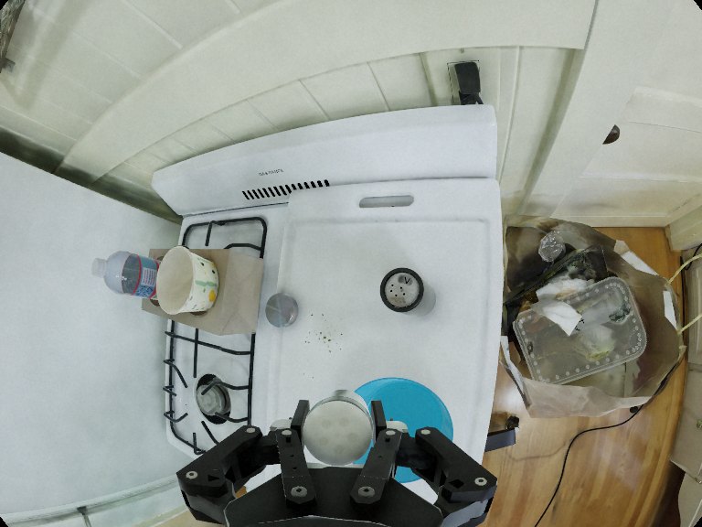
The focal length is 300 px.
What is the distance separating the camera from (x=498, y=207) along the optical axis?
315mm

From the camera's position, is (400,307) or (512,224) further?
(512,224)

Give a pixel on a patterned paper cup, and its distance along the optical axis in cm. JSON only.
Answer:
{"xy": [176, 294], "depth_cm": 37.4}

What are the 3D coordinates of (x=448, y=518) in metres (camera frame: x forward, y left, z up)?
(0.083, -0.038, -0.100)

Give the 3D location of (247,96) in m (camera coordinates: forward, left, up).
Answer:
(0.300, 0.123, 0.197)

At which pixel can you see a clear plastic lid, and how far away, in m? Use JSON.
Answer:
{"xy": [549, 355], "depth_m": 0.411}

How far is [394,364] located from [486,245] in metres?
0.171

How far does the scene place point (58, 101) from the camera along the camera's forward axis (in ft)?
0.771

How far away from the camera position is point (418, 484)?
0.281 m

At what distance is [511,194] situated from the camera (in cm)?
58.0

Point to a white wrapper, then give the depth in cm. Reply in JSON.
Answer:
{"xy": [548, 309], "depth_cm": 42.0}

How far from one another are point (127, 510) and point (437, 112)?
0.920 metres

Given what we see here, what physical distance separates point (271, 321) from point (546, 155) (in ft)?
1.592

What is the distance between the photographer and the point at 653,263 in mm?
866

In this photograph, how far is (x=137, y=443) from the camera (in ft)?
1.472

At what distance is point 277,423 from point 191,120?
1.247 ft

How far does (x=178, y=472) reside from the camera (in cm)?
9.2

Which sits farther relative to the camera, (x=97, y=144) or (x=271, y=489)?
(x=97, y=144)

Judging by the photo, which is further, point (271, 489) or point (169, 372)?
point (169, 372)

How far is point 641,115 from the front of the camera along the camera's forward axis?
0.339 meters
